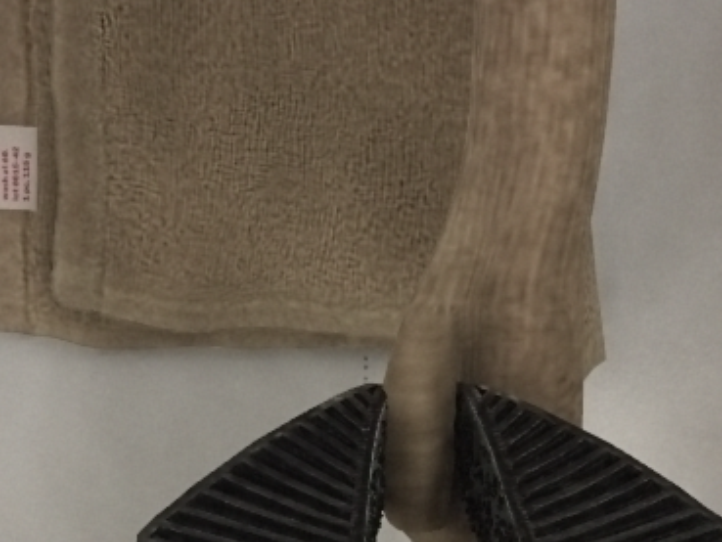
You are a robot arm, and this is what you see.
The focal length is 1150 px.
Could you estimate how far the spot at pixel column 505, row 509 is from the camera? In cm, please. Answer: 14.3 cm
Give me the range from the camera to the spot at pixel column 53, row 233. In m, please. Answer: 0.385 m
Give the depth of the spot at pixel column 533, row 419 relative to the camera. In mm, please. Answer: 162 mm
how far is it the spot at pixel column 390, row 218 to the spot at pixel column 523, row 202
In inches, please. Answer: 7.8 in
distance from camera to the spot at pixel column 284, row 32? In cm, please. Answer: 37.2 cm
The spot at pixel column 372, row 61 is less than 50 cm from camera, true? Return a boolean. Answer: True
